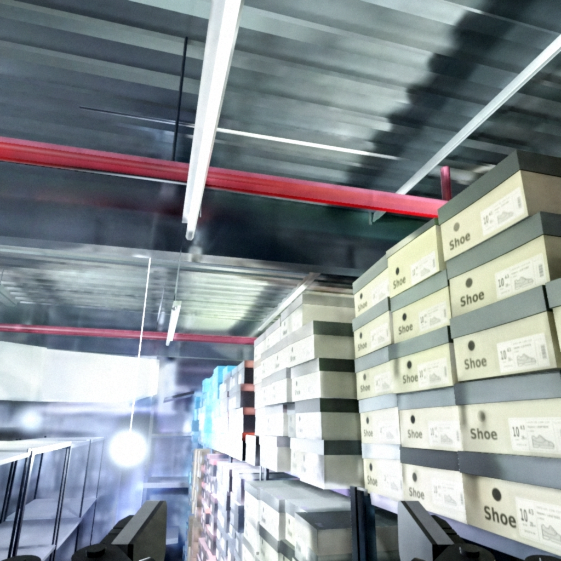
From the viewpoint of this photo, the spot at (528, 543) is 24.6in away.
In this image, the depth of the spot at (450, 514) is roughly 31.6in.
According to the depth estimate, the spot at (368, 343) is 46.4in from the camera.
